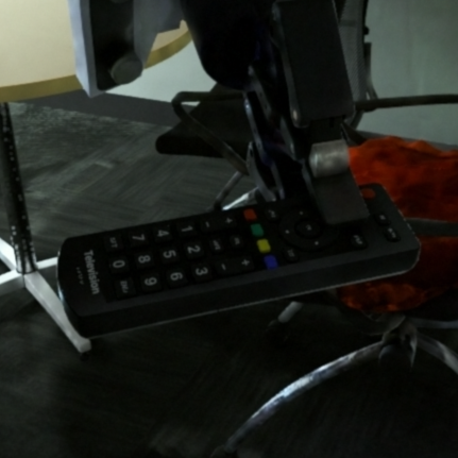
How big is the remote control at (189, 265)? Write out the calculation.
Physical size ≈ 16.0 cm
Opposite edges: (59, 291), (406, 222)
Size in pixels = √((406 − 59)² + (291 − 222)²) = 354 px
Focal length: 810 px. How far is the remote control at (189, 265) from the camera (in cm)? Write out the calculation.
Depth = focal length × physical size / size in pixels = 810 × 16.0 / 354 = 36.6 cm
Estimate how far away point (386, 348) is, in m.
1.263
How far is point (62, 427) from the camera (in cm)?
169.2
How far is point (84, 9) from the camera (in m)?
0.426
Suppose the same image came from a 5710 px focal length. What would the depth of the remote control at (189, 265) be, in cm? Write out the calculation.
Depth = focal length × physical size / size in pixels = 5710 × 16.0 / 354 = 258.1 cm
